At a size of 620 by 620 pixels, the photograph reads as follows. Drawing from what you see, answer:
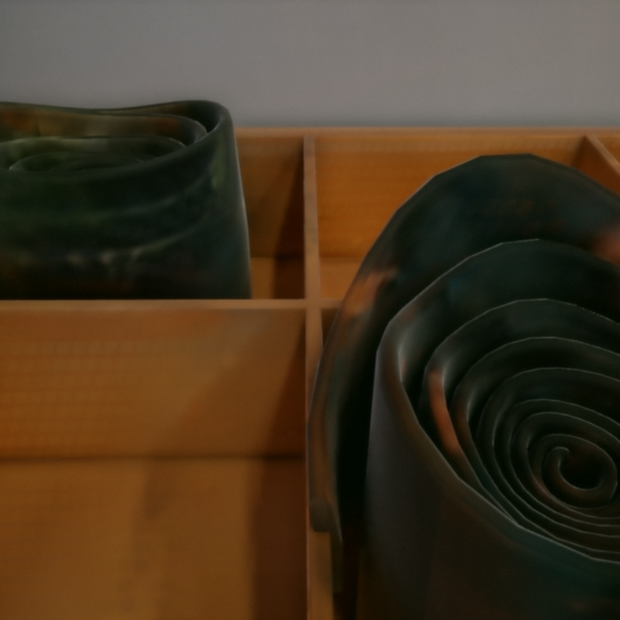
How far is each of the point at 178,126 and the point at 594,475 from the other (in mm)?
125

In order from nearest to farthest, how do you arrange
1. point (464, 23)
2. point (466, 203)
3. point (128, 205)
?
point (466, 203)
point (128, 205)
point (464, 23)

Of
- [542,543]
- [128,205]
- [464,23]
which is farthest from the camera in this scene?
[464,23]

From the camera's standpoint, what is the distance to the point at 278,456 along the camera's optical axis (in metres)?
0.154

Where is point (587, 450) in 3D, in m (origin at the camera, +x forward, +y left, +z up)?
(0.103, -0.043, -0.022)

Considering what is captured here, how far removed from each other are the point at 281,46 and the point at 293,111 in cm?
1.9

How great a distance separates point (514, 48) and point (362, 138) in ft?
0.171

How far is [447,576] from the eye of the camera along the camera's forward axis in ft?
0.245

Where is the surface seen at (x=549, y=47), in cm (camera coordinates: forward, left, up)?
(19.7, -7.1, 7.8)

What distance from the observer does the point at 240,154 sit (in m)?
0.200

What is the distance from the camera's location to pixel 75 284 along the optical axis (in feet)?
0.462

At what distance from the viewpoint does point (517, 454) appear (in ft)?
0.326

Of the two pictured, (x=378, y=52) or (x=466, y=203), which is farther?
(x=378, y=52)

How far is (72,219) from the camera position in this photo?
13.1 cm

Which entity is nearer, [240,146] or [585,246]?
[585,246]

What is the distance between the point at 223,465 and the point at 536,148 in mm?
131

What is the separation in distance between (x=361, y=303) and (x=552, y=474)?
0.038 meters

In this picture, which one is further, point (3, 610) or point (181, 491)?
point (181, 491)

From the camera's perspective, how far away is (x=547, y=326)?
109mm

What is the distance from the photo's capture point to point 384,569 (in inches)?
3.59

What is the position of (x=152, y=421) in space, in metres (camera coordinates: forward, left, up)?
(0.147, 0.035, -0.025)

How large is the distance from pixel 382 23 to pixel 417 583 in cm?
15.9

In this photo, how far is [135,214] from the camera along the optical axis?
5.31 inches
